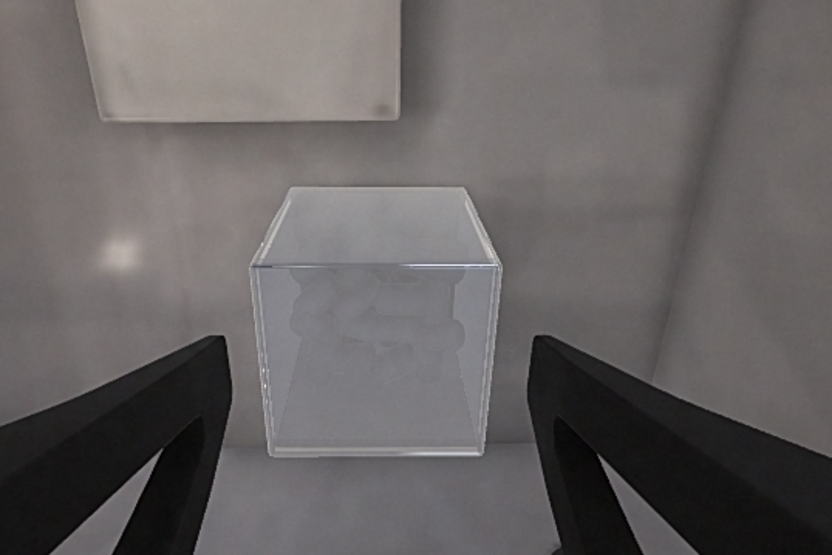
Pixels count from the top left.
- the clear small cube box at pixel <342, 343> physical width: 4.3 centimetres
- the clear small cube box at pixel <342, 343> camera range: 9.2 centimetres
